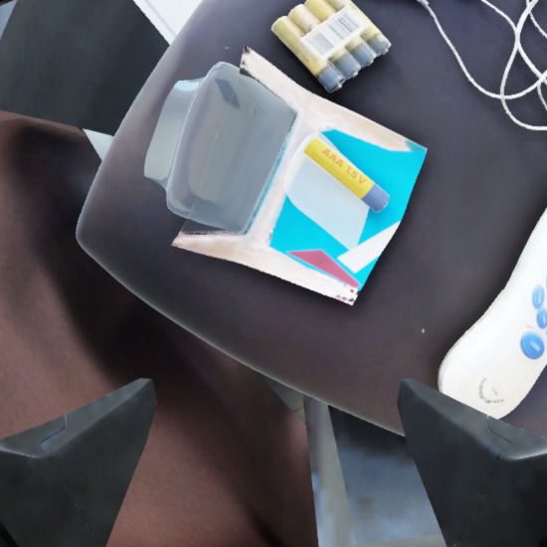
### In this picture, how far from the camera is the opened blister packaging at 228,114? (Unit: mm) Return JSON.
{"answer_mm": 121}

### In this picture, how far from the camera is the battery packaging at 309,191? (Unit: mm) Return JSON.
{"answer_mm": 155}

### In this picture, how far from the camera is the point at 127,230? (Unit: mm) Return JSON.
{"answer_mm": 170}

### In this picture, how far from the camera is the point at 37,520? (Unit: mm) Return JSON.
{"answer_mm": 46}

### In this picture, how far from the camera is the point at 466,187? (Unit: mm) Return JSON.
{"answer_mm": 160}

### In this picture, how far from the camera is the point at 163,424? (Unit: mm) Return JSON.
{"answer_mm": 319}

### Looking at this photo, what's the depth of the point at 441,26? (Unit: mm) Return JSON.
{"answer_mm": 139}

